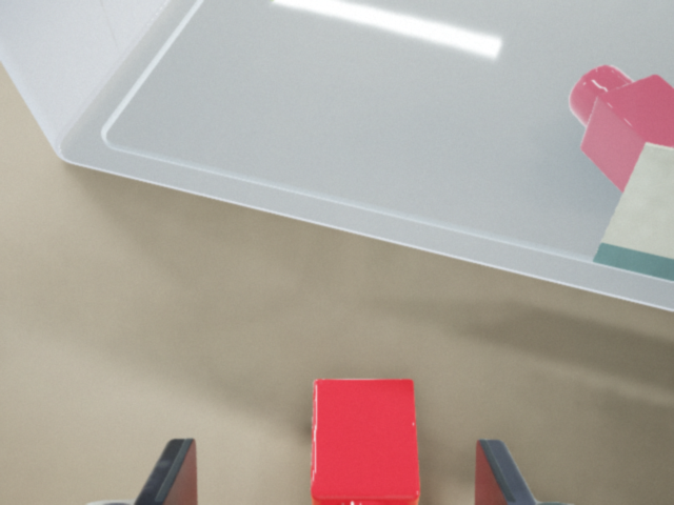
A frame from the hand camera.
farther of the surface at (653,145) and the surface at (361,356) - the surface at (361,356)
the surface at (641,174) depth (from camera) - 229 mm
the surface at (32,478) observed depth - 252 mm
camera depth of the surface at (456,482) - 248 mm
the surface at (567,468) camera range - 250 mm
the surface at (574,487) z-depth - 246 mm
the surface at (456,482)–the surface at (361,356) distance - 57 mm
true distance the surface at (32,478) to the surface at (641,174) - 223 mm
